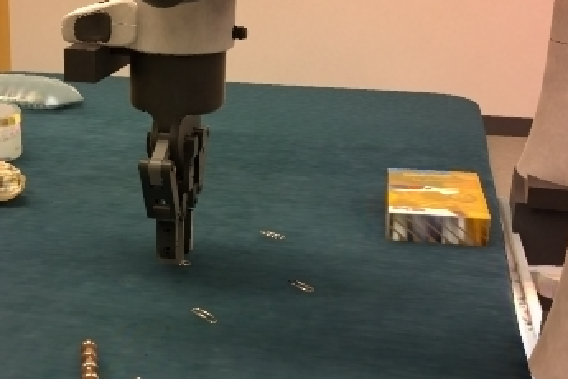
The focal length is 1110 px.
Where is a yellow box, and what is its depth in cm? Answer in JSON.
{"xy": [450, 195], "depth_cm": 103.4}
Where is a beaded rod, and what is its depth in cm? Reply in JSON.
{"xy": [91, 356], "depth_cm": 72.9}
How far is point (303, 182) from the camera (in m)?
1.164
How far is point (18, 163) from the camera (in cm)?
121.0
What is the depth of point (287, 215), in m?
1.056
